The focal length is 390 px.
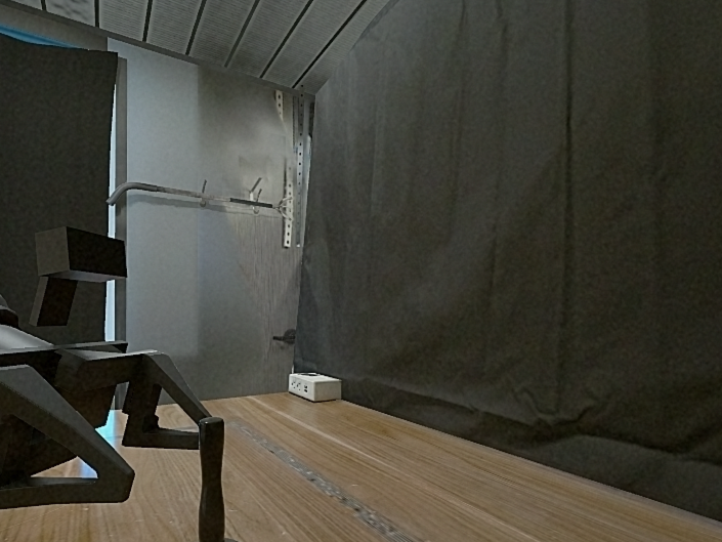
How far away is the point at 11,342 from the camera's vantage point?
0.695ft

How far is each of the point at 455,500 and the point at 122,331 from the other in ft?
6.027

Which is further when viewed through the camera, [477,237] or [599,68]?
[477,237]

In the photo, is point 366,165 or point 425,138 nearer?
point 425,138

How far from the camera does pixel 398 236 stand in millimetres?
804

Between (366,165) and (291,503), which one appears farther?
(366,165)

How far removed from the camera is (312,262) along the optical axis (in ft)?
3.715

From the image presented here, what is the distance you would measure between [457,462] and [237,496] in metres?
0.276

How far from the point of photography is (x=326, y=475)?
0.433 meters

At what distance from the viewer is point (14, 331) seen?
0.743 feet

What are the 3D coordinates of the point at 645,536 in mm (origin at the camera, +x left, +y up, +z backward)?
(-236, -224, -332)

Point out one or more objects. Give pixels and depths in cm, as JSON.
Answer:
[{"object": "white power outlet box", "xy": [300, 384], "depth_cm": 88.2}]

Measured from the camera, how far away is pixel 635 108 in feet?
1.577

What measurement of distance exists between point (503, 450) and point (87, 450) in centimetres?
53.8

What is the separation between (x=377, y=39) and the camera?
924mm

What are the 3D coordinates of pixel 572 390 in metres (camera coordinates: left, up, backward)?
(-0.252, -0.148, -0.487)

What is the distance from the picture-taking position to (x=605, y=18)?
0.525 metres

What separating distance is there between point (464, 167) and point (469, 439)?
43.5 centimetres
